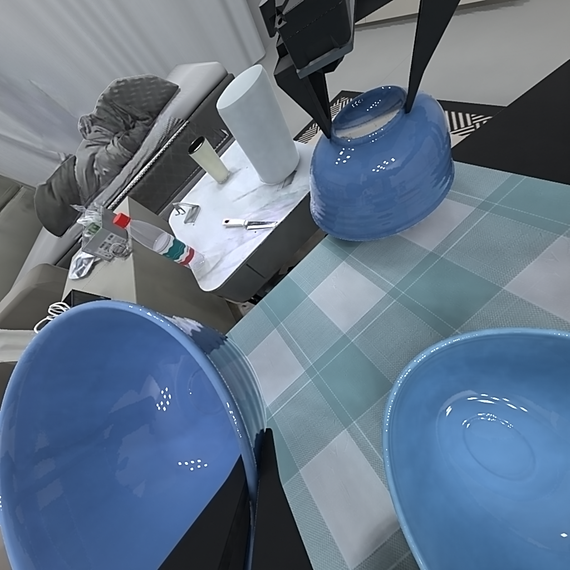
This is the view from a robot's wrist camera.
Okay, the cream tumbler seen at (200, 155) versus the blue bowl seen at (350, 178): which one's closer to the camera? blue bowl
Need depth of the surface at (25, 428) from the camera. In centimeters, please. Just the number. 11.6
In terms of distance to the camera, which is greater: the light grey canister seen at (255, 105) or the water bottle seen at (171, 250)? water bottle
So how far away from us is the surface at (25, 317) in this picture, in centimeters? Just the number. 89.2
